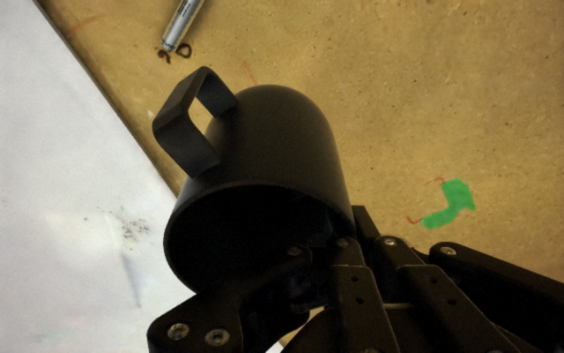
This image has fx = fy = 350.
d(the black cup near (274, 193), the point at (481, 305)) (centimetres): 13
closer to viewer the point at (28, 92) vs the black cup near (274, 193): black cup near (274, 193)
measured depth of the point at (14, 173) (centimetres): 36
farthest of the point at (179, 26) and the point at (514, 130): point at (514, 130)
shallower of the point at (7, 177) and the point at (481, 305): point at (481, 305)
